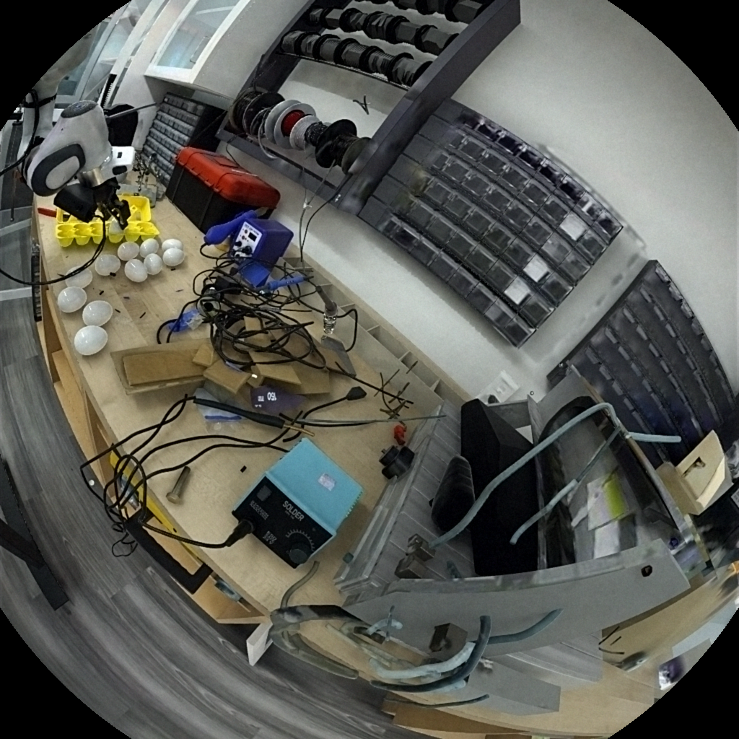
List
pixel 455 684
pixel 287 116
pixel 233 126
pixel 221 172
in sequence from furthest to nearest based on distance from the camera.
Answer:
1. pixel 233 126
2. pixel 221 172
3. pixel 287 116
4. pixel 455 684

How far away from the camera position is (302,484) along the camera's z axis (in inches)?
13.83

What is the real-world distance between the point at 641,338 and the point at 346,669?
37.05 inches

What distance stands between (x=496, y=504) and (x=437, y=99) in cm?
95.7

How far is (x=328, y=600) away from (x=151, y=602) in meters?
0.97

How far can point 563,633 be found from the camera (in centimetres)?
19.5

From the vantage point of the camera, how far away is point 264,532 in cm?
31.8

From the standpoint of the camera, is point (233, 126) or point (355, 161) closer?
point (355, 161)

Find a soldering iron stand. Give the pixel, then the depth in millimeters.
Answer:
(336, 346), 775 millimeters

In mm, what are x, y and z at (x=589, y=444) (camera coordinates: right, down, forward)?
(364, 125, 399)

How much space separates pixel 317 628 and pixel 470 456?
14.28 inches

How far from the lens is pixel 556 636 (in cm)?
19.9

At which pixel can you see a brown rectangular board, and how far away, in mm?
(169, 370), 392 mm

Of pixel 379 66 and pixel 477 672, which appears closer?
pixel 477 672

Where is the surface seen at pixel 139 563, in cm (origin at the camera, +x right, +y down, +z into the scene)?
(-86.4, 73.1, 73.6)

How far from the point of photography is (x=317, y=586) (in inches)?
12.98

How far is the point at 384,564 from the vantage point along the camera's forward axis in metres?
0.29

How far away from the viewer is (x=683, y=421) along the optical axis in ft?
1.82

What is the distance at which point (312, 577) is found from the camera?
336mm
